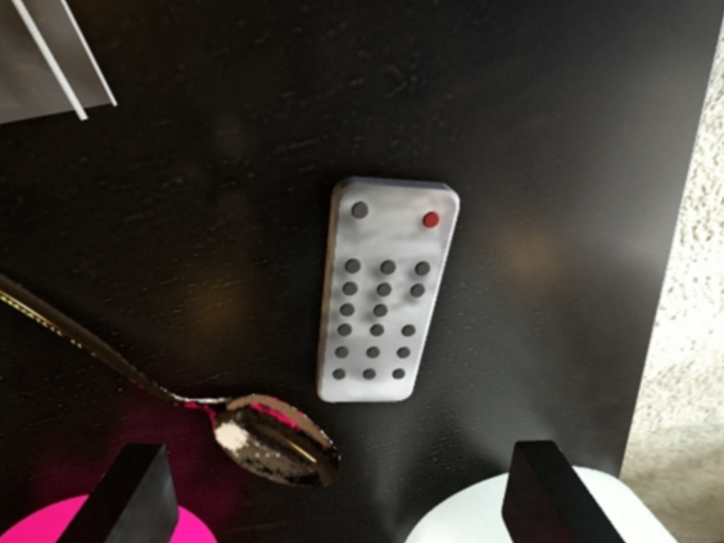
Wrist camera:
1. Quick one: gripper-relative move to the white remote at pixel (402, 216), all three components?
2.1 cm right / 3.7 cm up / 6.1 cm forward
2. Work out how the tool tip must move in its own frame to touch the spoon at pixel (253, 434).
4.2 cm left / 7.4 cm down / 7.5 cm forward
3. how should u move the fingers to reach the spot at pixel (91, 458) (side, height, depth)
12.1 cm left / 8.6 cm down / 7.2 cm forward
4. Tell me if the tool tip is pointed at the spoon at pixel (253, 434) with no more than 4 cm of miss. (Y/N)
N
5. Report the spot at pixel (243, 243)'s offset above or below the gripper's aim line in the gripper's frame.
2.5 cm up
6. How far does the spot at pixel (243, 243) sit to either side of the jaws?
3.5 cm left
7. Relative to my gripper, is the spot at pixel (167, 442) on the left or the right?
left
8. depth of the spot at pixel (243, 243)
about 13.7 cm
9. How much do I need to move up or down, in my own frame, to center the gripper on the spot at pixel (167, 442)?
7.9 cm down
